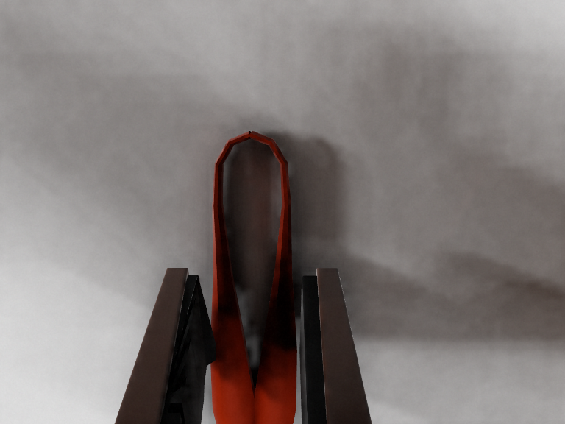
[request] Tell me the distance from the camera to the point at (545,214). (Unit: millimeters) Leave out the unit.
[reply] 129
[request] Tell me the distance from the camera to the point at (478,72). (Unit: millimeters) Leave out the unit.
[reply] 124
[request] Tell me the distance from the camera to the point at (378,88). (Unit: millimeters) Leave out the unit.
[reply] 124
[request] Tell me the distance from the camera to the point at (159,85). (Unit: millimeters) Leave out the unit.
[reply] 124
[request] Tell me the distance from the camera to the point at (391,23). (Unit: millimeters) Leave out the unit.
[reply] 122
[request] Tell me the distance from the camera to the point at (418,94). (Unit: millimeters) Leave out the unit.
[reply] 125
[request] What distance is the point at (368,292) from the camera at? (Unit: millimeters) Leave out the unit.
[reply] 132
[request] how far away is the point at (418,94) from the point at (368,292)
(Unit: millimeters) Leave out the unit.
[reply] 47
